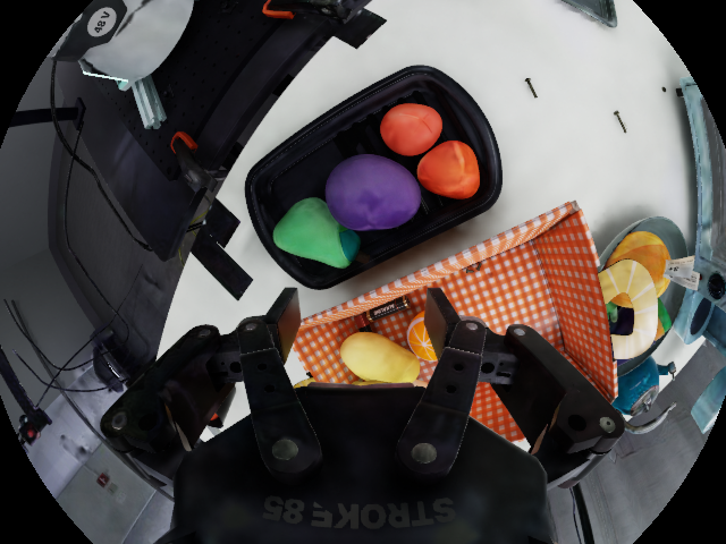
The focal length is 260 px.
Answer this for the image: the green pear at (309, 215) closer to the camera than the purple fruit at (385, 181)? Return a boolean.
=> false
Give the 3D distance separating the red fruit at (448, 167) and the teal kettle at (636, 382). Use millimetres.
=> approx. 456 millimeters
What's the camera depth reading for the teal kettle at (636, 382)? Use millimetres.
=> approx. 230 millimeters
Compare the depth of pixel (200, 117) and the red fruit at (448, 167). Which is farther?
=> pixel (200, 117)
In three-dimensional space, how far apart are the battery at (387, 306) and the purple fruit at (385, 181)? Use millimetres.
=> approx. 136 millimeters
Estimate depth: the battery at (387, 306). Use millimetres.
=> approx. 278 millimeters
Let me know the depth of pixel (237, 105). Use millimetres.
=> approx. 246 millimeters
distance camera pixel (221, 141)
Use millimetres.
=> approx. 265 millimeters
